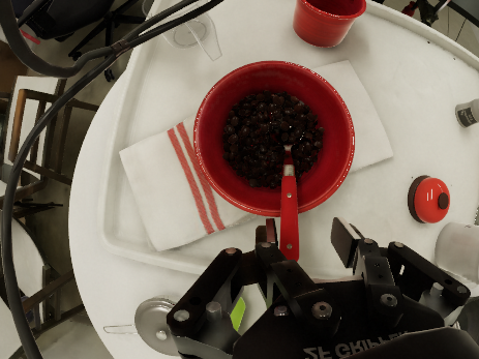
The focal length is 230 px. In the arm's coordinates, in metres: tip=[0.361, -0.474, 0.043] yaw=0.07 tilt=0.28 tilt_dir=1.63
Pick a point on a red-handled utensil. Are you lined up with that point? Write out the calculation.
Red-handled utensil: at (289, 189)
Where the gripper would land: (296, 223)
Offset right in the picture ≈ -0.004 m
Offset up in the picture ≈ 0.030 m
Picture right, in the arm's axes = (cos(yaw), sin(yaw)) = (cos(0.07), sin(0.07)) = (0.998, 0.070)
Picture up, in the arm's axes = (-sin(yaw), cos(yaw)) = (-0.070, 0.998)
Move = offset right · picture right + offset up · picture up = -0.004 · (0.998, 0.070) + 0.030 · (-0.070, 0.998) = (-0.006, 0.030) m
Target = tip + move = (0.361, -0.474) + (-0.006, 0.030) = (0.355, -0.444) m
Length of the move = √((-0.006)² + 0.030²) = 0.031 m
Lined up (within 0.02 m)? 0.031 ≥ 0.02, so no
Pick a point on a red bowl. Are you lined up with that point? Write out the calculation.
Red bowl: at (322, 101)
Where the gripper would land: (296, 223)
Offset right in the picture ≈ 0.039 m
Offset up in the picture ≈ 0.129 m
Picture right, in the arm's axes = (cos(yaw), sin(yaw)) = (cos(0.07), sin(0.07)) = (0.998, 0.070)
Picture up, in the arm's axes = (-sin(yaw), cos(yaw)) = (-0.070, 0.998)
Move = offset right · picture right + offset up · picture up = 0.039 · (0.998, 0.070) + 0.129 · (-0.070, 0.998) = (0.030, 0.131) m
Target = tip + move = (0.361, -0.474) + (0.030, 0.131) = (0.391, -0.343) m
Length of the move = √(0.030² + 0.131²) = 0.134 m
Lined up (within 0.02 m)? 0.134 ≥ 0.02, so no
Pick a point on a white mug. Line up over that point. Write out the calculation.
White mug: at (476, 257)
Where the gripper would land: (296, 223)
Offset right in the picture ≈ 0.245 m
Offset up in the picture ≈ -0.051 m
Picture right, in the arm's axes = (cos(yaw), sin(yaw)) = (cos(0.07), sin(0.07)) = (0.998, 0.070)
Picture up, in the arm's axes = (-sin(yaw), cos(yaw)) = (-0.070, 0.998)
Move = offset right · picture right + offset up · picture up = 0.245 · (0.998, 0.070) + (-0.051) · (-0.070, 0.998) = (0.248, -0.034) m
Target = tip + move = (0.361, -0.474) + (0.248, -0.034) = (0.609, -0.508) m
Length of the move = √(0.248² + (-0.034)²) = 0.250 m
Lined up already (within 0.02 m)? 0.250 ≥ 0.02, so no
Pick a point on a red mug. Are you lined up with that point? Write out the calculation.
Red mug: at (334, 6)
Where the gripper would land: (296, 223)
Offset right in the picture ≈ 0.082 m
Offset up in the picture ≈ 0.302 m
Picture right, in the arm's axes = (cos(yaw), sin(yaw)) = (cos(0.07), sin(0.07)) = (0.998, 0.070)
Picture up, in the arm's axes = (-sin(yaw), cos(yaw)) = (-0.070, 0.998)
Move = offset right · picture right + offset up · picture up = 0.082 · (0.998, 0.070) + 0.302 · (-0.070, 0.998) = (0.061, 0.307) m
Target = tip + move = (0.361, -0.474) + (0.061, 0.307) = (0.422, -0.167) m
Length of the move = √(0.061² + 0.307²) = 0.313 m
Lined up (within 0.02 m)? 0.313 ≥ 0.02, so no
